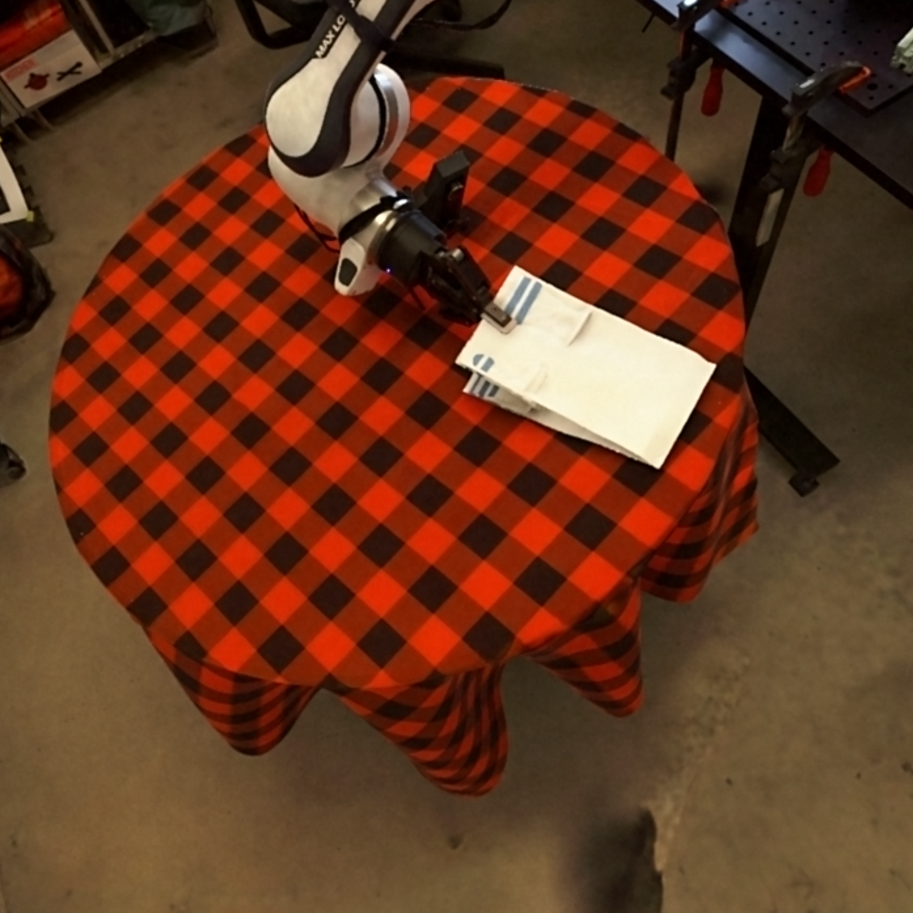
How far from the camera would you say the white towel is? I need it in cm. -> 84.0 cm.
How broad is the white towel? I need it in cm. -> Probably around 14.3 cm.
